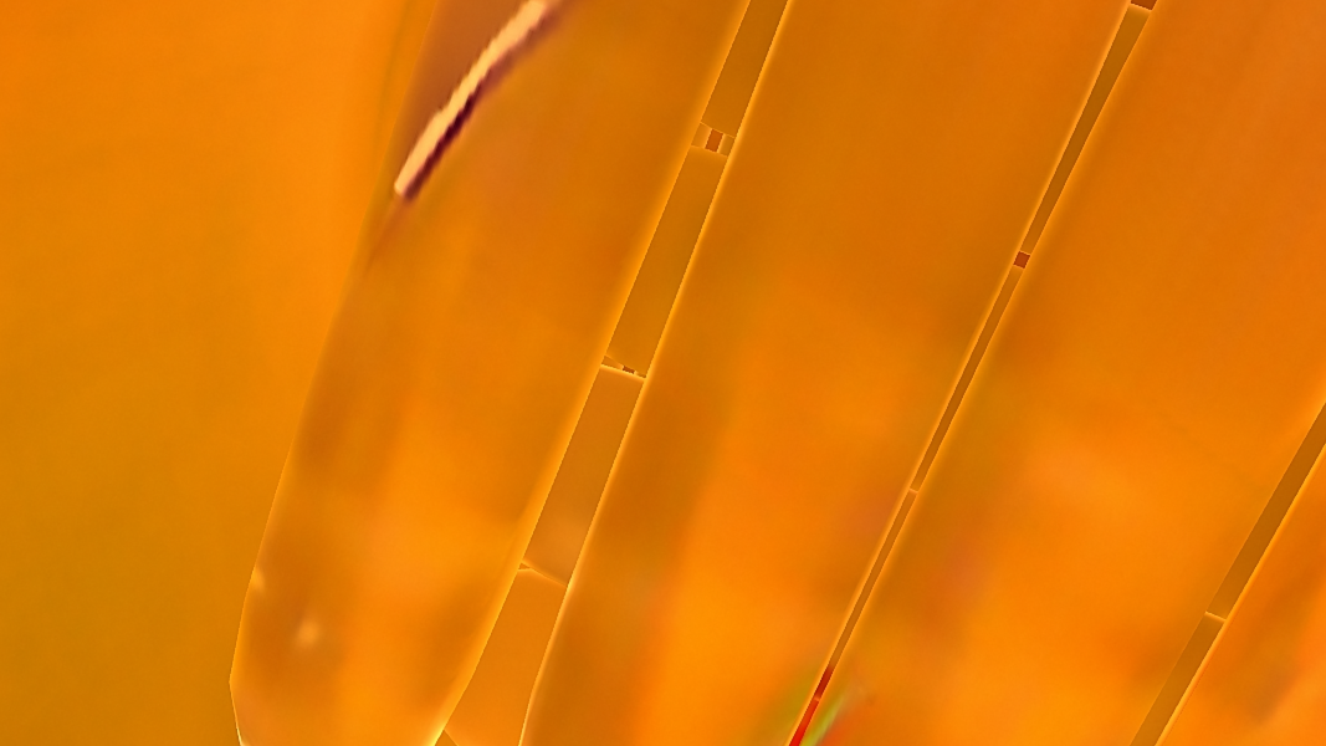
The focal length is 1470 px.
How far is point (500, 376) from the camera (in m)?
0.260
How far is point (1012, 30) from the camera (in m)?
0.219
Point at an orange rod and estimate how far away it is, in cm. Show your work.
Pixel: (689, 587)
Edge pixels: (684, 274), (958, 383)
Apparent span = sqrt((958 - 684)^2 + (383 - 274)^2) = 295 px
Physical span ≈ 5.0 cm
Depth = focal length * physical span / apparent span = 1470 * 5.0 / 295 = 24.9 cm
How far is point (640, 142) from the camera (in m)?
0.248
